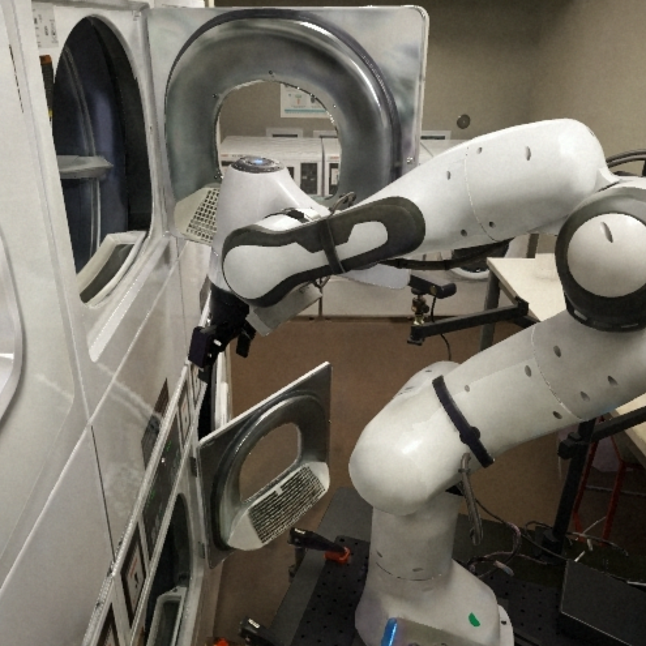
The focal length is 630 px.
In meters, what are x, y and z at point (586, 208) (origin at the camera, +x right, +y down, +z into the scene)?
(0.216, -0.094, 0.514)

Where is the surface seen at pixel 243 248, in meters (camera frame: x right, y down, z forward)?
(-0.090, -0.084, 0.706)

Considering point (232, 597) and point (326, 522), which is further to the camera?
point (232, 597)

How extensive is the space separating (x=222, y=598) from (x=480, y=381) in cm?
195.2

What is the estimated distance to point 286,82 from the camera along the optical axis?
3.640 feet

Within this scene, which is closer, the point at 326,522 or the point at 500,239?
the point at 500,239

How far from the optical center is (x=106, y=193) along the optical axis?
4.546 feet

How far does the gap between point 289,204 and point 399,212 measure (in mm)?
201

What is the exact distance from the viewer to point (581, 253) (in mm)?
513

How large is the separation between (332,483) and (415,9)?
227.0 centimetres

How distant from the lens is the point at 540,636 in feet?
3.058

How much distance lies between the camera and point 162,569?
1835 mm

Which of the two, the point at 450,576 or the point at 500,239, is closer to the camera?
the point at 500,239

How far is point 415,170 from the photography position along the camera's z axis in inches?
25.71

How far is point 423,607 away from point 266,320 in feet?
1.393

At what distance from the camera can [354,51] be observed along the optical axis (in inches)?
39.76

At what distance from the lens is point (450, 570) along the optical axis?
841mm
